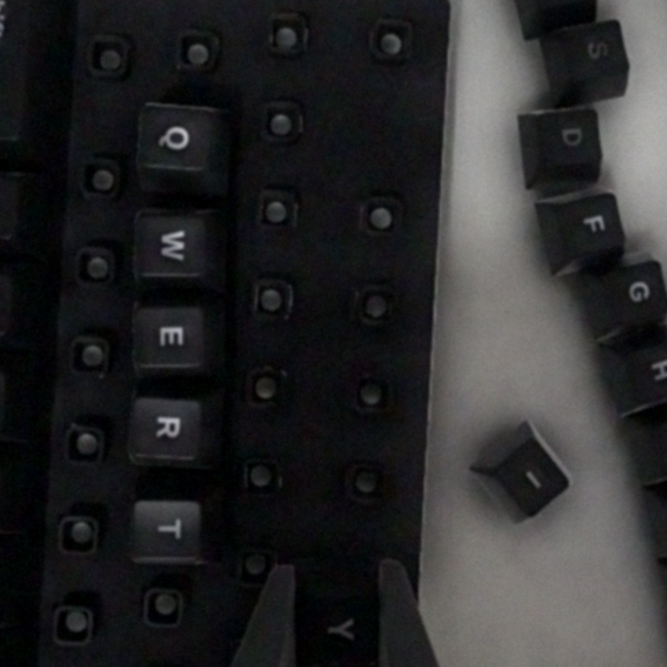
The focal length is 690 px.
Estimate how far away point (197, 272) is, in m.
0.137
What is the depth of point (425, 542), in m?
0.168
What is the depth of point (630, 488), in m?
0.172
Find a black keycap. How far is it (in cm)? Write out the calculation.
Location: (631, 298)
Opposite edges: (617, 259), (634, 330)
Size in pixels = sqrt((634 - 617)^2 + (330 - 259)^2) = 73 px
Actual size ≈ 1.7 cm
Depth = focal length * actual size / size in pixels = 690 * 1.7 / 73 = 16.1 cm
